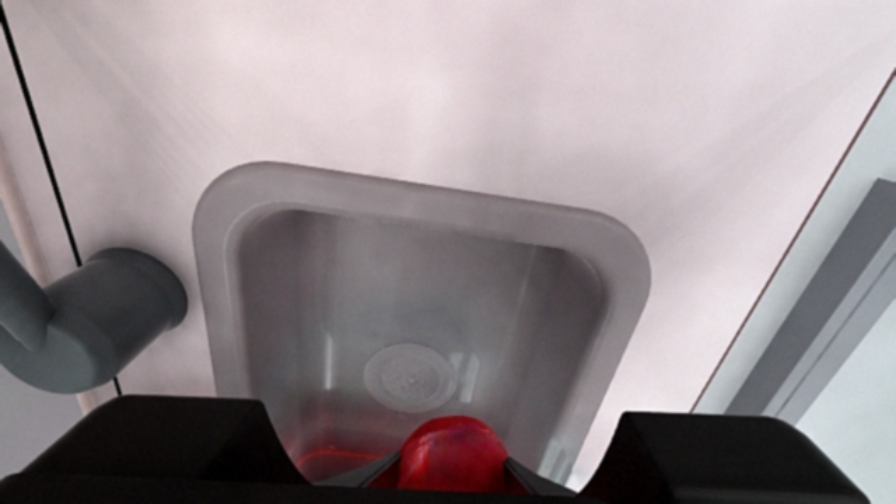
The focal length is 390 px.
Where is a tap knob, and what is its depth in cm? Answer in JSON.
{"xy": [111, 305], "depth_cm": 13.3}
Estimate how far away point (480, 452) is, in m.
0.125
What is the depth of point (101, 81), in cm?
12.7
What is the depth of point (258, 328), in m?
0.181
